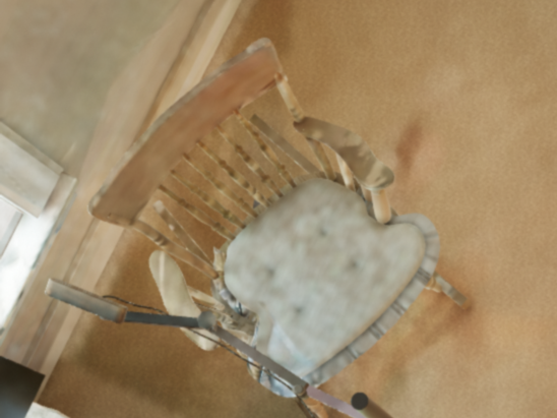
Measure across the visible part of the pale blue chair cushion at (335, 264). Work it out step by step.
Physical size ≈ 42.2 cm
Edges: (255, 326), (403, 214)
Apparent size = √((403 - 255)² + (326 - 214)²) = 186 px
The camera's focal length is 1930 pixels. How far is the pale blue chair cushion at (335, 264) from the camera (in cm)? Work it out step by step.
Distance = focal length × physical size / apparent size = 1930 × 42.2 / 186 = 437.9 cm
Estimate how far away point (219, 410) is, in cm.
484.3
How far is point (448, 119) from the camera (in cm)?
488.9
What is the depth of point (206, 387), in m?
4.87
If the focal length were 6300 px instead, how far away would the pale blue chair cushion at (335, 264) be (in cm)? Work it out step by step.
Distance = focal length × physical size / apparent size = 6300 × 42.2 / 186 = 1429.4 cm
